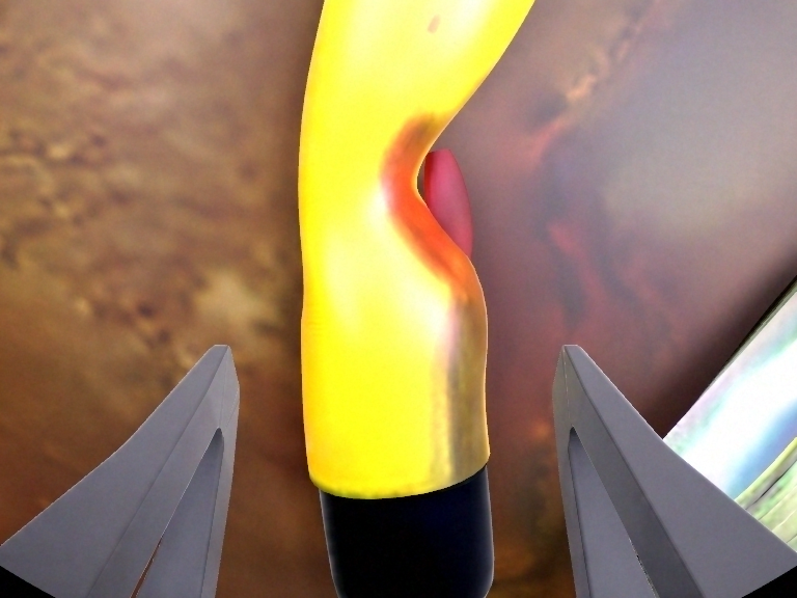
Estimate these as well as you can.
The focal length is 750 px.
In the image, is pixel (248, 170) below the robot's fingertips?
no

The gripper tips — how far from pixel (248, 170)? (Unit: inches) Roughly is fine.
4 in

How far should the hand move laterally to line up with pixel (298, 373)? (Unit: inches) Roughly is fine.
left by 1 in

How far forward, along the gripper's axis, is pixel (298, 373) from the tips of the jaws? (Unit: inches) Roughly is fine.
2 in

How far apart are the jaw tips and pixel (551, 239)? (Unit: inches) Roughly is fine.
3 in

